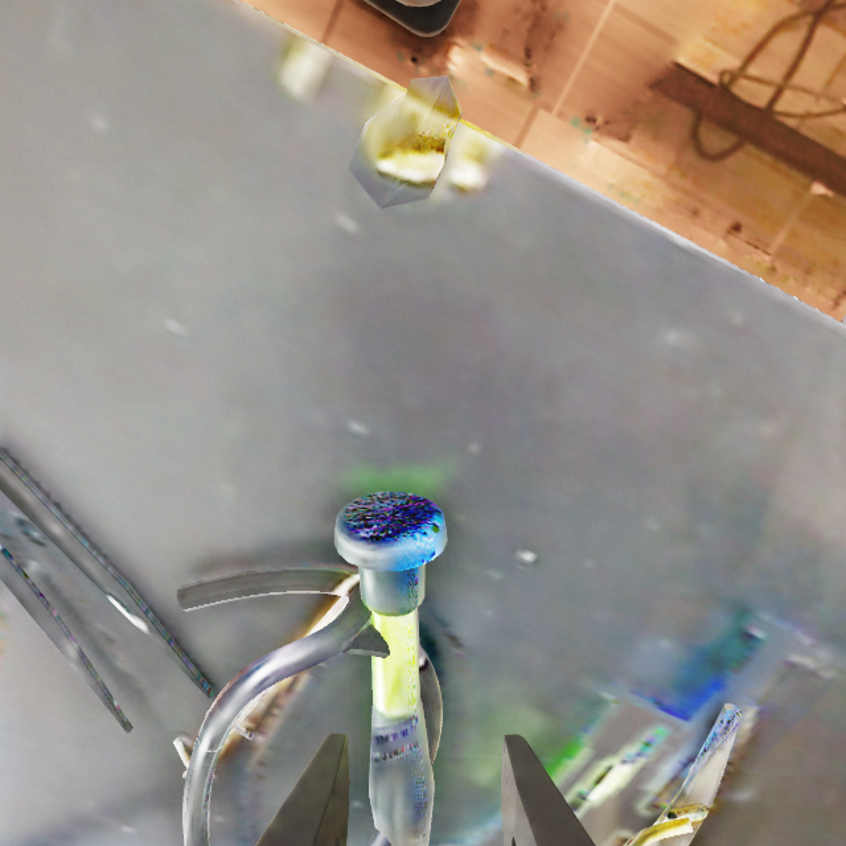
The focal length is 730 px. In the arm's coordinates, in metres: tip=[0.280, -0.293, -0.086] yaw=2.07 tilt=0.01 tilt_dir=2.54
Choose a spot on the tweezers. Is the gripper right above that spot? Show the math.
Tweezers: at (115, 588)
Spot straight below the gripper: (424, 724)
Offset right in the image ~ -0.054 m
Offset up in the image ~ 0.024 m
Image right, in the arm's axes = (cos(yaw), sin(yaw)) = (cos(2.07), sin(2.07)) = (-0.479, 0.878)
Image up, in the arm's axes = (-sin(yaw), cos(yaw)) = (-0.878, -0.479)
Move = offset right * image right + offset up * image up = -0.054 * (-0.479, 0.878) + 0.024 * (-0.878, -0.479) = (0.005, -0.059) m
New position = tip + move = (0.280, -0.293) + (0.005, -0.059) = (0.285, -0.352) m
Distance to move = sqrt(0.005**2 + (-0.059)**2) = 0.059 m
Lined up (within 0.02 m)? 0.059 >= 0.02, so no
